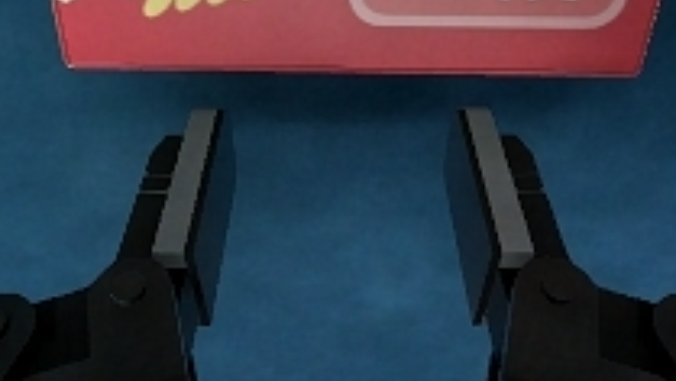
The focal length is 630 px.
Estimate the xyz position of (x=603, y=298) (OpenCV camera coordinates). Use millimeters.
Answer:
(41, 16, 101)

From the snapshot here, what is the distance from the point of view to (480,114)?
12.3 cm

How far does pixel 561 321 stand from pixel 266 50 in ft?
0.201

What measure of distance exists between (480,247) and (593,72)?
1.40 inches

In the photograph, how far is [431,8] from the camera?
0.323 feet

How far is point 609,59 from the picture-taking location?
10.4 cm

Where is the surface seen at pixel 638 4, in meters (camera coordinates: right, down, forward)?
(0.049, -0.030, 0.098)

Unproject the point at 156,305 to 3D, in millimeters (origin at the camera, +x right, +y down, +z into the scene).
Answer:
(-26, 16, 94)

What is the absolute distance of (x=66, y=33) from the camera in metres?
0.101

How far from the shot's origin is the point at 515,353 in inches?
3.52

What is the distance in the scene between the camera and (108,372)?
0.286 feet

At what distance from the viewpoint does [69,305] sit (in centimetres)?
10.0

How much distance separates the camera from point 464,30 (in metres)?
0.101

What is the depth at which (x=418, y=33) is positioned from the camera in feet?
0.332
